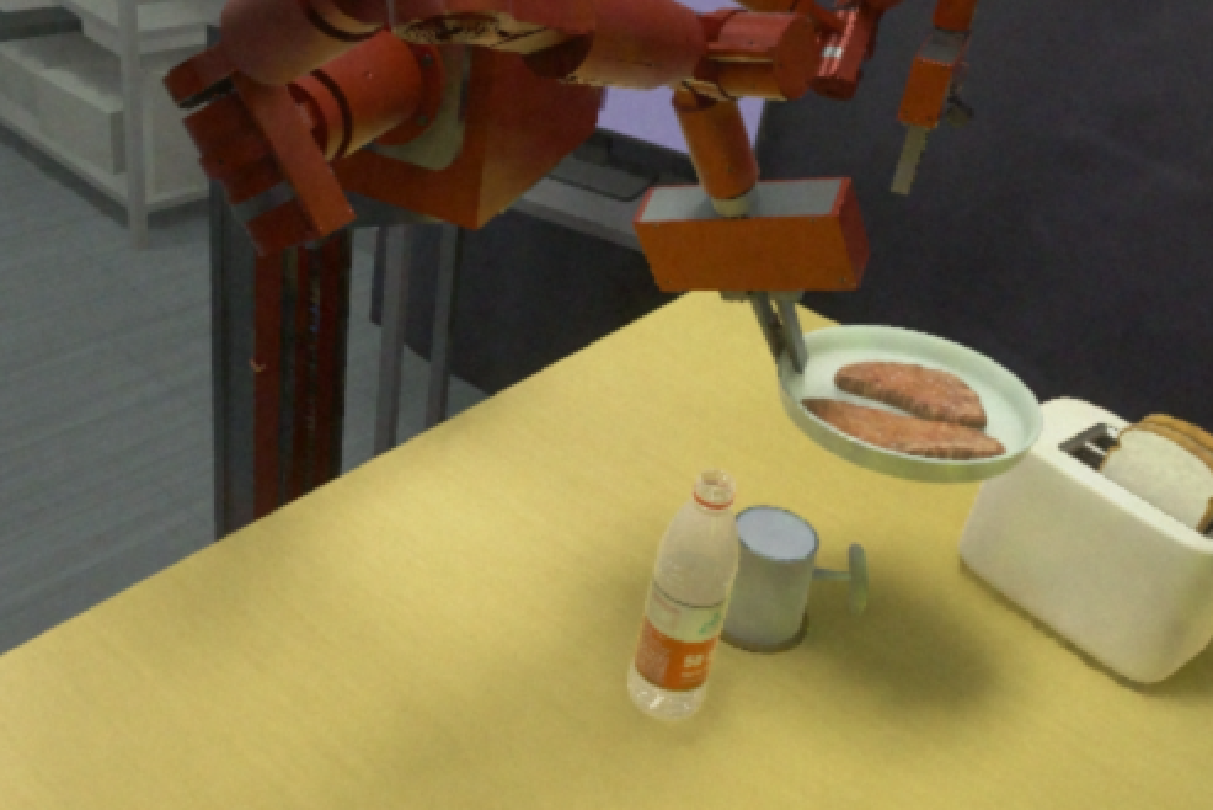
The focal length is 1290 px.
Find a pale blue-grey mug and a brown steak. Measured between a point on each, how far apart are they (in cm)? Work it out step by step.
Pale blue-grey mug: at (771, 552), depth ≈ 117.1 cm
Brown steak: at (923, 392), depth ≈ 105.0 cm
Difference across the image ≈ 17.9 cm
Depth difference = 117.1 − 105.0 = 12.1 cm
Straight-line distance = √(difference across the image² + depth difference²) = √(17.9² + 12.1²) = 21.6 cm
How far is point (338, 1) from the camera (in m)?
0.718
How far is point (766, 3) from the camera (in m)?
1.568
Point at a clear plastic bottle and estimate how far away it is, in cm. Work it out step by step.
Pixel: (660, 648)
Opposite edges: (649, 584), (727, 603)
Apparent span = √((727 − 649)² + (603 − 584)²) = 80 px
Real span ≈ 6.1 cm
Distance from the camera = focal length × real span ÷ apparent span = 1290 × 6.1 ÷ 80 = 98.4 cm
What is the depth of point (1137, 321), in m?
1.757
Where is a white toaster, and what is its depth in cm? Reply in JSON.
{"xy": [1128, 577], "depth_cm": 110.5}
